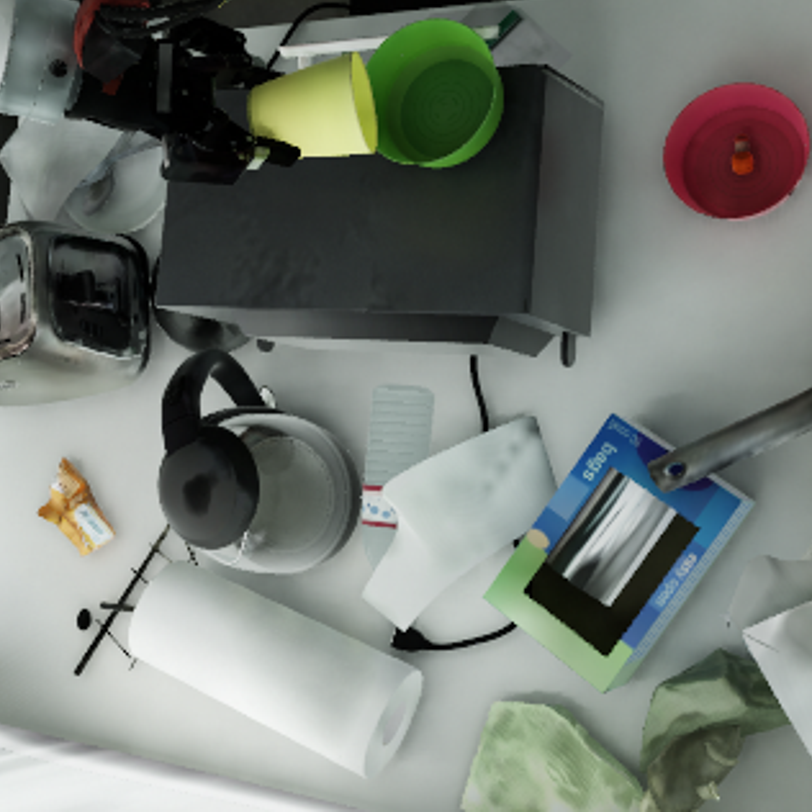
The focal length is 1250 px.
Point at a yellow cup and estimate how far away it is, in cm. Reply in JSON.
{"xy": [325, 114], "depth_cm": 90.5}
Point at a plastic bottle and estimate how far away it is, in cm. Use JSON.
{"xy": [404, 422], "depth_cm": 117.3}
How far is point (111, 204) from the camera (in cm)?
143.8
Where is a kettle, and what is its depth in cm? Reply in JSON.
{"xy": [258, 517], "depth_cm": 110.4}
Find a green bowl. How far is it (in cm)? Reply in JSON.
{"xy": [420, 78], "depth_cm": 104.5}
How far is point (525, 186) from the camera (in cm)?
98.9
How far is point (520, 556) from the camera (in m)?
1.08
